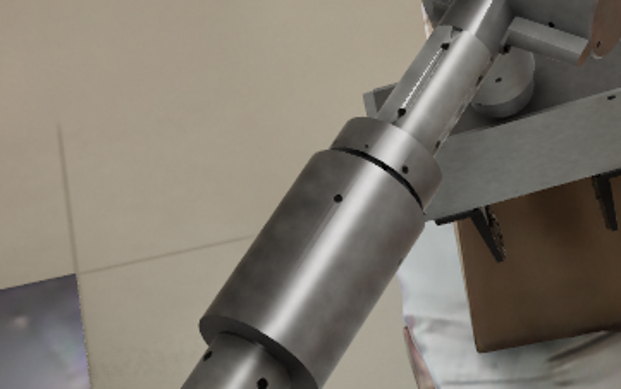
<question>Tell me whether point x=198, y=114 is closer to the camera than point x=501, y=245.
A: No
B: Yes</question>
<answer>A</answer>
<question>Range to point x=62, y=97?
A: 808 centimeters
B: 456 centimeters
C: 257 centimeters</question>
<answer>C</answer>
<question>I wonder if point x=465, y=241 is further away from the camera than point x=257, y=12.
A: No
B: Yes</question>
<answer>A</answer>
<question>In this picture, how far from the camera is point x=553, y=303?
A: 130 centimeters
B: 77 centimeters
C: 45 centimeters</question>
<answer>A</answer>
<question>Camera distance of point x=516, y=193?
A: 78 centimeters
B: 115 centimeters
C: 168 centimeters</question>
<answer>B</answer>
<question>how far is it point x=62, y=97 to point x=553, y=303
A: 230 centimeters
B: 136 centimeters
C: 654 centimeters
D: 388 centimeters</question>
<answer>B</answer>
